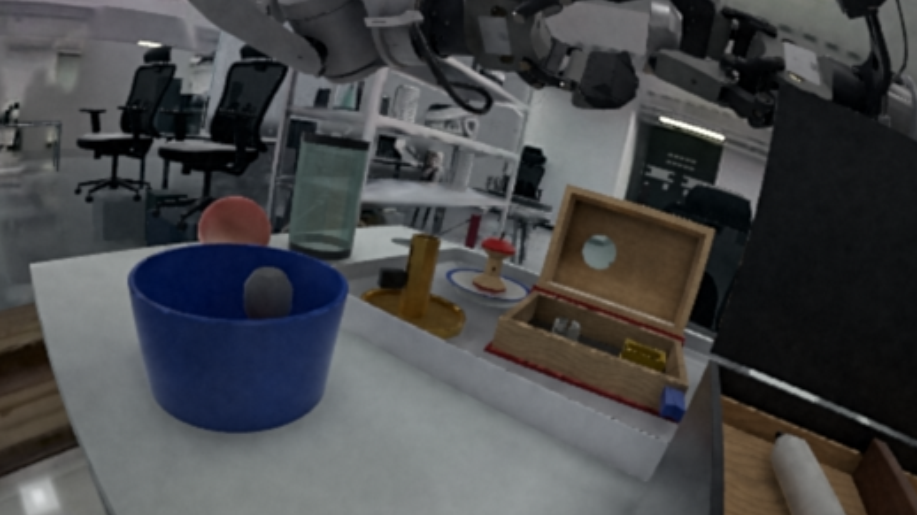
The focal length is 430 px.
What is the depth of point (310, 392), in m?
0.218
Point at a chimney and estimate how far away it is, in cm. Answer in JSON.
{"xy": [335, 169], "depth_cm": 45.8}
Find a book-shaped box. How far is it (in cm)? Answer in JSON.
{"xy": [551, 338], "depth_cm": 31.6}
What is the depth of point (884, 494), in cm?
9.0
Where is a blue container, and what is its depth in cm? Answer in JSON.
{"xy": [259, 384], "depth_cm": 18.7}
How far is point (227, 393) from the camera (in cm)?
18.1
